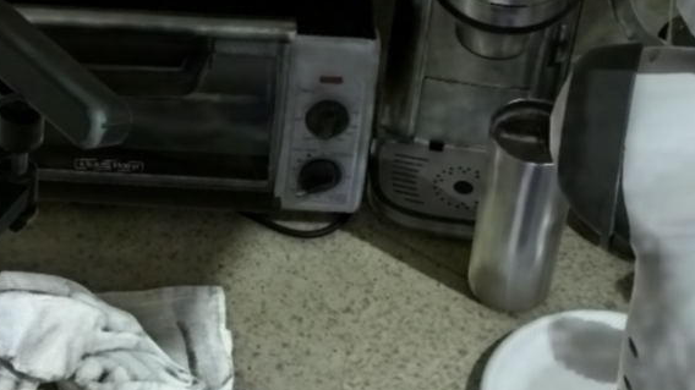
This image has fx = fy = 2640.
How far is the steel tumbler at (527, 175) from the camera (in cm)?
240.8
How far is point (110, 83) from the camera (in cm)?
220.6
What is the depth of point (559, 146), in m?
1.530
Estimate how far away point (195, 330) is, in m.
2.254
